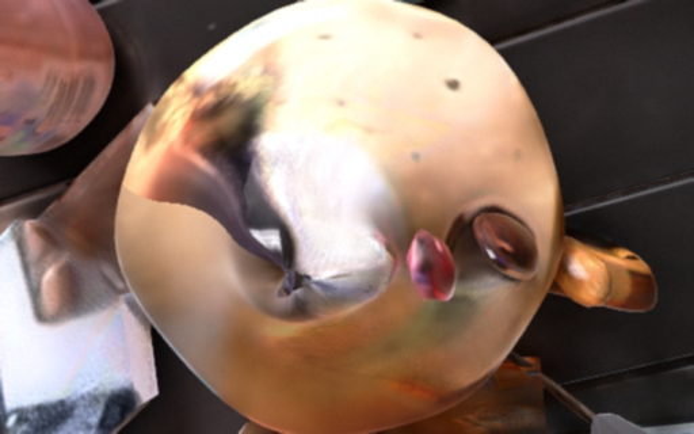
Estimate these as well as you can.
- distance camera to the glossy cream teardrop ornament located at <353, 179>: 157 mm.
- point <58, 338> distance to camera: 287 mm.
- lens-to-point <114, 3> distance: 288 mm.
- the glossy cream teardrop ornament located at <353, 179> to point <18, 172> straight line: 192 mm.
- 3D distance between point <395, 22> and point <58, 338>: 170 mm.
